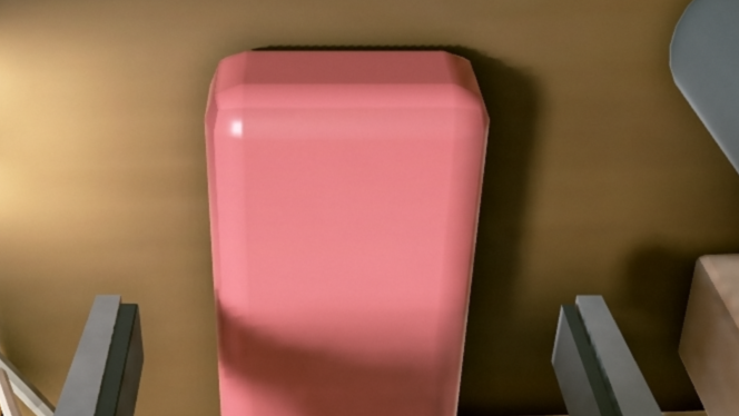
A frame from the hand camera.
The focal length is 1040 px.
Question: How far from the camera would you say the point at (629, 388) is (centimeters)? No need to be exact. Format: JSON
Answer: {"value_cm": 15}

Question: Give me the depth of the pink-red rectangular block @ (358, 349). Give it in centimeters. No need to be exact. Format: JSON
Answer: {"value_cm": 18}

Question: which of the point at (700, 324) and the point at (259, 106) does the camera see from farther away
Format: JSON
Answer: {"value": "point at (700, 324)"}

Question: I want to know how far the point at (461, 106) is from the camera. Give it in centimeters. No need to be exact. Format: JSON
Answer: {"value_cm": 16}

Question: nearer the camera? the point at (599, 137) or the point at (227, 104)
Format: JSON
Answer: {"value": "point at (227, 104)"}

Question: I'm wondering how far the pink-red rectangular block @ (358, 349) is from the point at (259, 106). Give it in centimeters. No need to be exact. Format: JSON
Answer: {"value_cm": 5}

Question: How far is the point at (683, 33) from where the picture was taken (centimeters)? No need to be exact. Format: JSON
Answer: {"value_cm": 18}

